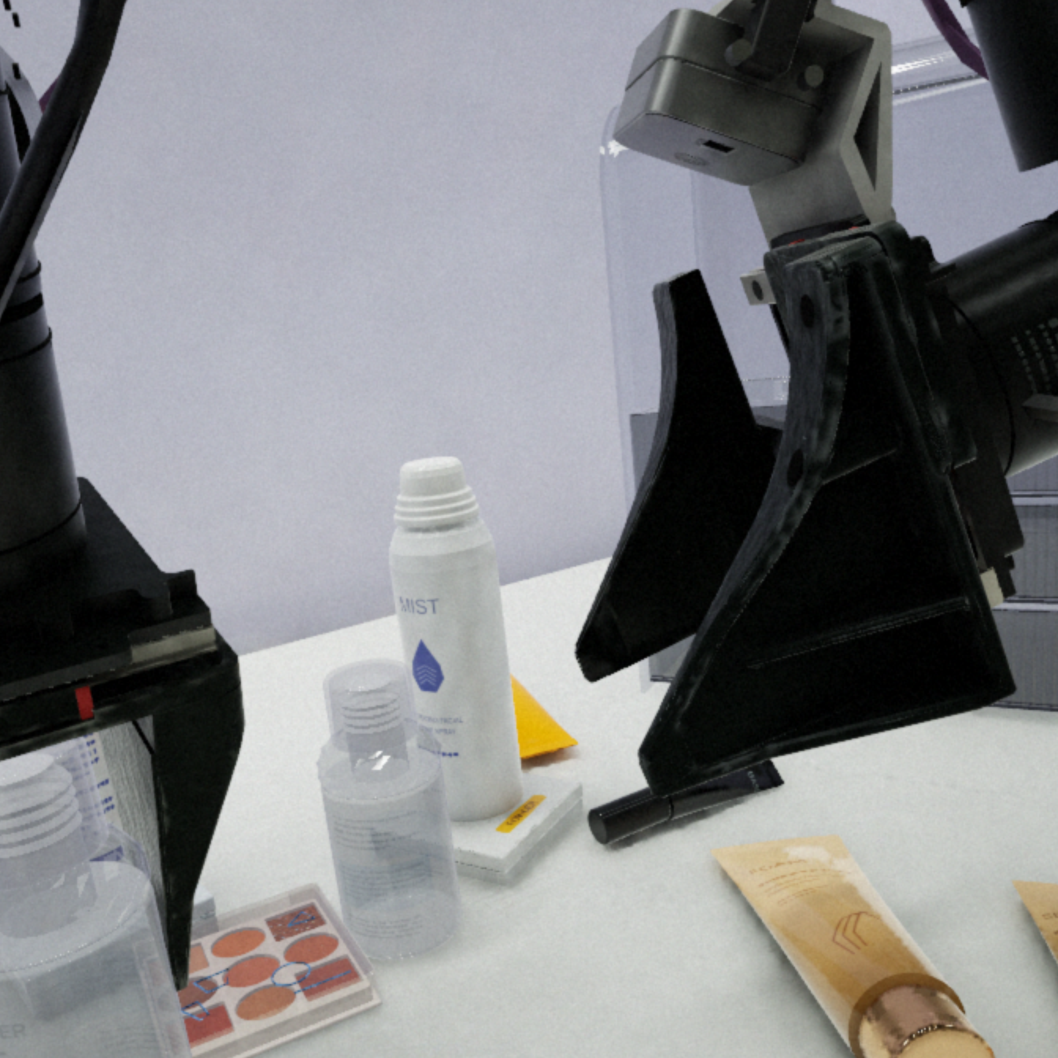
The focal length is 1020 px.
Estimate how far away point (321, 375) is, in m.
0.778
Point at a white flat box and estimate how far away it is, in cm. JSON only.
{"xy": [498, 857], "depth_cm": 41.7}
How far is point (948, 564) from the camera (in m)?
0.212
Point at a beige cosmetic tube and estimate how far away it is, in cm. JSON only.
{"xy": [866, 947], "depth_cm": 29.9}
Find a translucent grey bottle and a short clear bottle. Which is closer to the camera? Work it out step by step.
Translucent grey bottle: pixel (378, 843), depth: about 35.6 cm
Short clear bottle: pixel (30, 973), depth: about 20.9 cm
Depths: 20.9 < 35.6
Closer: short clear bottle
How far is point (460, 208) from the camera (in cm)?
81.3
